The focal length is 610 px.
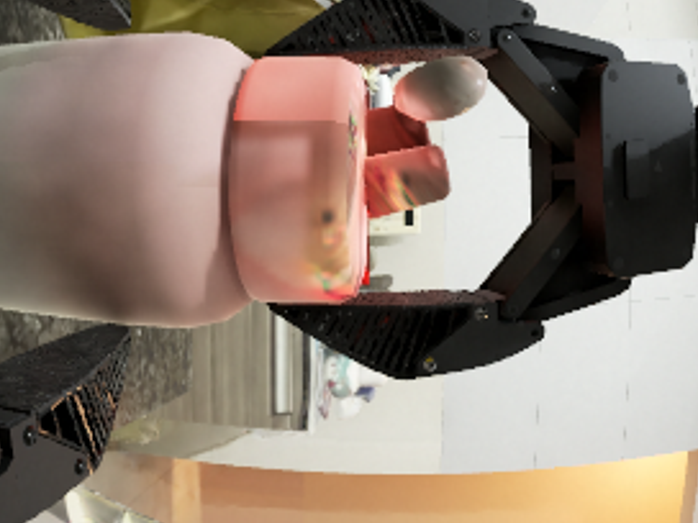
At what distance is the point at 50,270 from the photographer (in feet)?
0.55

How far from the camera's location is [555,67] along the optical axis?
0.21 meters

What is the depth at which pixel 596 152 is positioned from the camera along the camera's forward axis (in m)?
0.20

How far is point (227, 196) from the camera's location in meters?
0.17

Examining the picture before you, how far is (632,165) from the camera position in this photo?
0.20m

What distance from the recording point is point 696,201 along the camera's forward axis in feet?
0.69

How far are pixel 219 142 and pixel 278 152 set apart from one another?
0.02 m

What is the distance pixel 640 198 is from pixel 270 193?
0.438 feet

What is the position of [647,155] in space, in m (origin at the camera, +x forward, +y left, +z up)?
(0.199, -0.108, 0.034)

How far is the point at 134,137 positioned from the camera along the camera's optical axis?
0.15 metres

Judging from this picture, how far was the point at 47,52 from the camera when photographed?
0.562 feet

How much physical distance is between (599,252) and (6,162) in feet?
0.65

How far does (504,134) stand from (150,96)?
192.3cm

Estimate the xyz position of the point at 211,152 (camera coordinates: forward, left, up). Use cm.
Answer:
(16.0, 3.7, 2.9)

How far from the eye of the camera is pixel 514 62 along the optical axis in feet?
0.66

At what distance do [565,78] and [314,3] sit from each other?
113mm

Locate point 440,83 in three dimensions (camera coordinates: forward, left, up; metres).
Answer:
(0.172, -0.027, 0.052)

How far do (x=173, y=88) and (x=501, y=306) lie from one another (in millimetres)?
133
